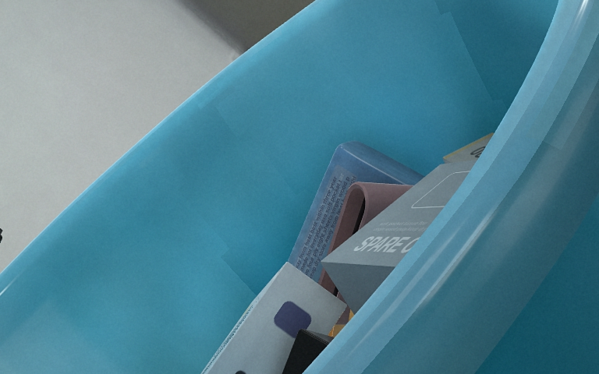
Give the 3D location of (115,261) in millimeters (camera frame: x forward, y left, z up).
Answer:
(387, 78, -32)

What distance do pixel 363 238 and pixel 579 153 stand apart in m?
0.114

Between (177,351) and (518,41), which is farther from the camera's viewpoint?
(177,351)

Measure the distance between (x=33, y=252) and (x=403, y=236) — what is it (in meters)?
0.213

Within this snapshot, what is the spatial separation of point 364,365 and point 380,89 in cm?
24.3

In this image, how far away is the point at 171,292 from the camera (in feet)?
1.277

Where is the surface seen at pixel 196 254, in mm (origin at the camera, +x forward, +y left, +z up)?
(391, 44, -29)

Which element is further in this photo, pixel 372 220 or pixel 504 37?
pixel 504 37

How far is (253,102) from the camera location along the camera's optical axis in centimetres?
37.8

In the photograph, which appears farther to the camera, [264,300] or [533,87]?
[264,300]

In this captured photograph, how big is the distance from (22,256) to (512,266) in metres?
0.304

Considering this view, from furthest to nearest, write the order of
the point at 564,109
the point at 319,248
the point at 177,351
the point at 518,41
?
1. the point at 177,351
2. the point at 319,248
3. the point at 518,41
4. the point at 564,109

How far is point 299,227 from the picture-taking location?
0.386 meters

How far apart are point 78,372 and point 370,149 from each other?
15.0 centimetres

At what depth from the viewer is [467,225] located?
12.1 cm

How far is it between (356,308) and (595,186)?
0.396 ft

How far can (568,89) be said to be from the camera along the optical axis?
13.4cm

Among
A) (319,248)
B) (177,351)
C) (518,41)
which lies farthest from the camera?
(177,351)

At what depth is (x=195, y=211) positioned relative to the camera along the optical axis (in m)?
0.390

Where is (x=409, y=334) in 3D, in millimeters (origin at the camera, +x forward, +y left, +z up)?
(114, -14, -19)

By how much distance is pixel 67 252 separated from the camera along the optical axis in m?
0.385

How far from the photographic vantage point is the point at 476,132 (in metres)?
0.326

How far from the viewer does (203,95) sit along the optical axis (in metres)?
0.387
